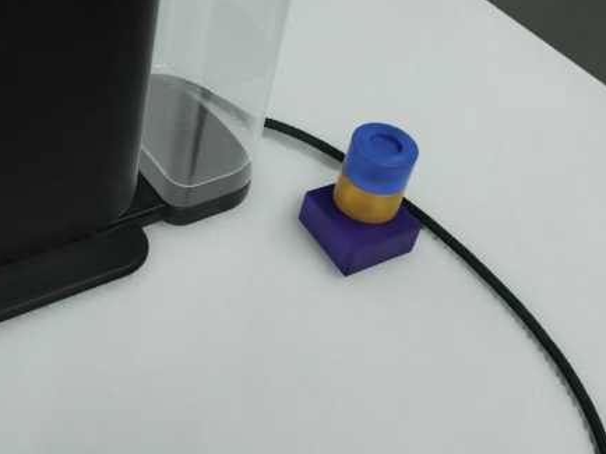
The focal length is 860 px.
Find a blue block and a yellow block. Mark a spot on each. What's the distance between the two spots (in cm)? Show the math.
Blue block: pixel (386, 147), depth: about 50.1 cm
Yellow block: pixel (374, 206), depth: about 50.0 cm
Difference across the image: about 3.5 cm
Depth difference = 50.1 - 50.0 = 0.1 cm
Distance = sqrt(difference across the image^2 + depth difference^2) = sqrt(3.5^2 + 0.1^2) = 3.5 cm
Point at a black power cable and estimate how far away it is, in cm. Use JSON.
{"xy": [506, 294], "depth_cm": 52.0}
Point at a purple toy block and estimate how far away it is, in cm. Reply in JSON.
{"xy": [334, 233], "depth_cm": 50.1}
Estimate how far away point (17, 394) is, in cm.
39.1
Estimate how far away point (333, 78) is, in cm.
65.9
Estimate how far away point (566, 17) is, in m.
1.442
